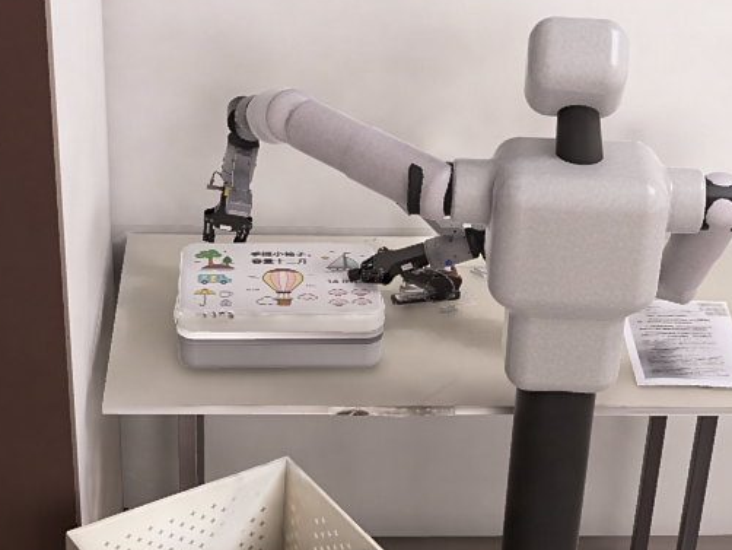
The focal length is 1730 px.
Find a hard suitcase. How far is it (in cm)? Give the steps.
Pixel: (277, 308)
Opposite edges: (175, 305), (384, 305)
Span in the image = 384 - 175 = 209 px
Actual span ≈ 35.9 cm
Distance = focal length × actual span / span in the image = 1730 × 35.9 / 209 = 297.2 cm
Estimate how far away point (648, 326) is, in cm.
318.1
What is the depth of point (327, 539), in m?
2.797
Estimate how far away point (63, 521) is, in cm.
285.6
